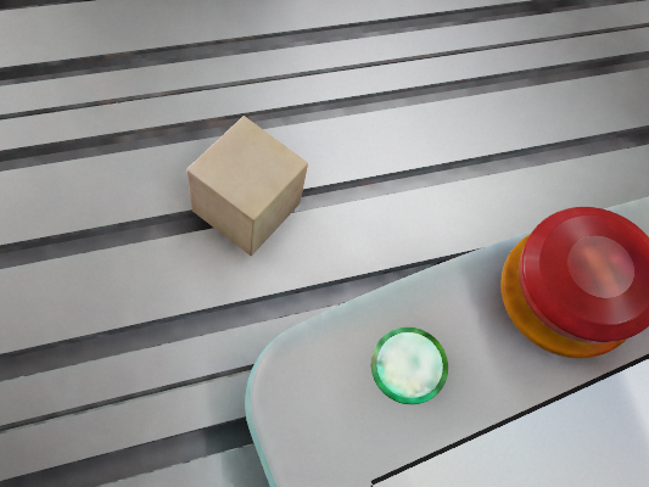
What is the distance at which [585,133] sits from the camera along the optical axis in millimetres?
276

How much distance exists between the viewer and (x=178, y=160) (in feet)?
0.80

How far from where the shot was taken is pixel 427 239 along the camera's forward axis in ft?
0.80

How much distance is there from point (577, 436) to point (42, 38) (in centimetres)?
25.1

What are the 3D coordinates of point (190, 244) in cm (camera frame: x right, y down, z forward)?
(-5.0, 0.0, 22.8)

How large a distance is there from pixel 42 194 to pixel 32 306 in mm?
44

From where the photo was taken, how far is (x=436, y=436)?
0.17 meters

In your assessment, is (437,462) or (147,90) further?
(147,90)

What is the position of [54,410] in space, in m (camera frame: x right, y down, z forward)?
(-0.087, 0.054, 0.198)

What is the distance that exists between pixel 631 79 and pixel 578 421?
18.8 cm

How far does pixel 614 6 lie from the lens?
31.2 cm

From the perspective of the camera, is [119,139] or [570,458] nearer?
[570,458]

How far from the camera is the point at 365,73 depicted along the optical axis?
0.27m

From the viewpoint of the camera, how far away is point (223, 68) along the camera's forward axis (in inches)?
10.39

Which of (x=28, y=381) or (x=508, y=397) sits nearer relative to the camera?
(x=508, y=397)

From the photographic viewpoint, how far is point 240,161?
0.689 ft

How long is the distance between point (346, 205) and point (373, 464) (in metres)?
0.10
